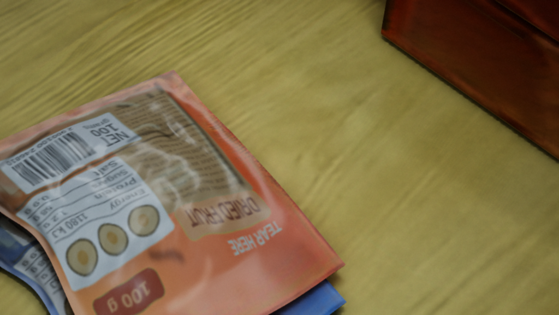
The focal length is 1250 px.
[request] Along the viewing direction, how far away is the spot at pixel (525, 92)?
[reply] 67.9 cm
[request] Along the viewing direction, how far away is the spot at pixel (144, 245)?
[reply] 60.8 cm
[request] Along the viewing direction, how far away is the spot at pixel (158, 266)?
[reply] 60.4 cm
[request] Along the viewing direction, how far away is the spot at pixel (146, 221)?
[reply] 61.5 cm
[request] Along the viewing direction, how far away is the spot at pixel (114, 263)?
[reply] 60.1 cm
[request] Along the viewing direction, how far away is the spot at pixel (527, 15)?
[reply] 64.5 cm
